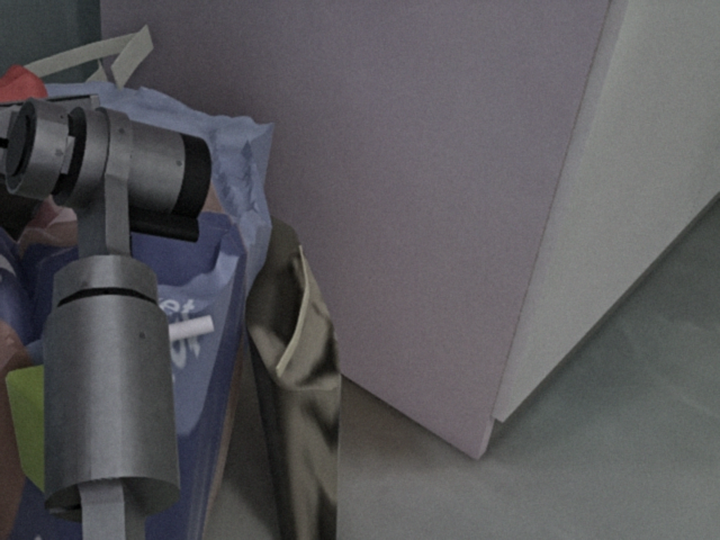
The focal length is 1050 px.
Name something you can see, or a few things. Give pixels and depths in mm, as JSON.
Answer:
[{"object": "shiny brown bag", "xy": [312, 359], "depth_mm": 836}]

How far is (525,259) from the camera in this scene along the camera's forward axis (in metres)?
0.923

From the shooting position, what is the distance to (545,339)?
3.349ft

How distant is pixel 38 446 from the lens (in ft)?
2.283

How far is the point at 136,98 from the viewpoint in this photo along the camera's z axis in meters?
0.981

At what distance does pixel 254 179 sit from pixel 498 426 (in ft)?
1.355

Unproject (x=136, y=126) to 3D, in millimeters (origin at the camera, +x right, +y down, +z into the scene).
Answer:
(-119, -76, 560)

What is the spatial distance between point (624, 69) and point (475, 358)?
0.328m

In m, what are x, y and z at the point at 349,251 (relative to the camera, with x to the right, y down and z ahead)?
(-0.011, -0.019, 1.061)

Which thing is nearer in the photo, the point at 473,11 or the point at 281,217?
the point at 473,11

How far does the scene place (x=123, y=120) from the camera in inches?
21.71

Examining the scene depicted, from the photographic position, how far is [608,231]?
1020 mm

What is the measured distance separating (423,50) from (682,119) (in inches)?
12.48

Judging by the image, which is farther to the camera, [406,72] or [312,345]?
[406,72]

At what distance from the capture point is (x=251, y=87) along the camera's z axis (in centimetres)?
103.7

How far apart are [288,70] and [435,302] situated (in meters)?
0.262

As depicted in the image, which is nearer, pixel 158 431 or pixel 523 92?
pixel 158 431

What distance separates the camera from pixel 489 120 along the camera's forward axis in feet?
2.876
